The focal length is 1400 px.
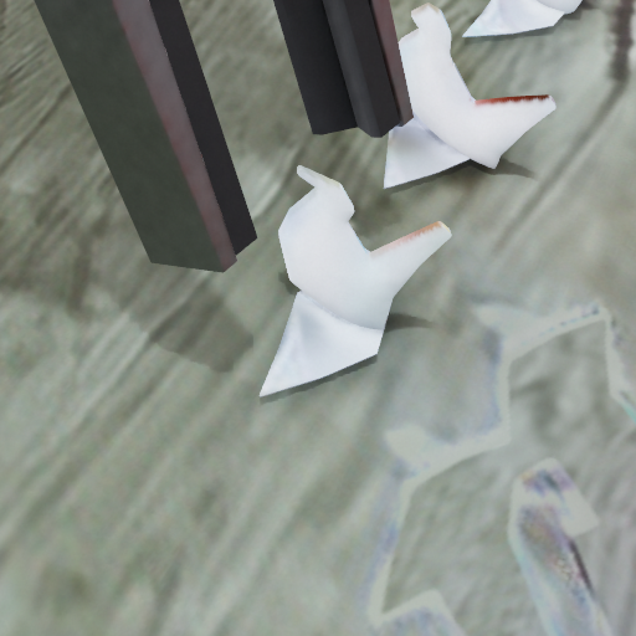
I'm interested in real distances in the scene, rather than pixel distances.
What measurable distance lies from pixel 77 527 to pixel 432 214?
130 millimetres

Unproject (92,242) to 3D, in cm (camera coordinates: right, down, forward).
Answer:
(-5.6, -1.9, 35.1)

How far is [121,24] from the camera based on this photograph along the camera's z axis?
0.249 metres

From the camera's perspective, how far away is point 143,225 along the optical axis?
0.930 feet

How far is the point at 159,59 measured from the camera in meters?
0.257

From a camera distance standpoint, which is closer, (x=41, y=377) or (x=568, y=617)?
(x=568, y=617)

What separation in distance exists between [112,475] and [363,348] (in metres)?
0.064

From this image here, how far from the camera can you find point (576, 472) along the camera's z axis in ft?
0.964

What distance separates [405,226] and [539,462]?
0.084 metres

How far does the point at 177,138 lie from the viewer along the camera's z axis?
0.262 meters

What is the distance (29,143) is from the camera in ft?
1.256

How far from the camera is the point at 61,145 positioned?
38.2 centimetres

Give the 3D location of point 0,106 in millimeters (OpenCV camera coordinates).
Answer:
(-90, -60, 396)

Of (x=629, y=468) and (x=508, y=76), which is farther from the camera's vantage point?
(x=508, y=76)

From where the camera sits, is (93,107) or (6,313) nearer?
(93,107)

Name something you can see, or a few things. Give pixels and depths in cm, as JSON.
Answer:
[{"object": "paper crane", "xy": [345, 328], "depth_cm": 32.5}]

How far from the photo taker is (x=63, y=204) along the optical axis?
362 millimetres
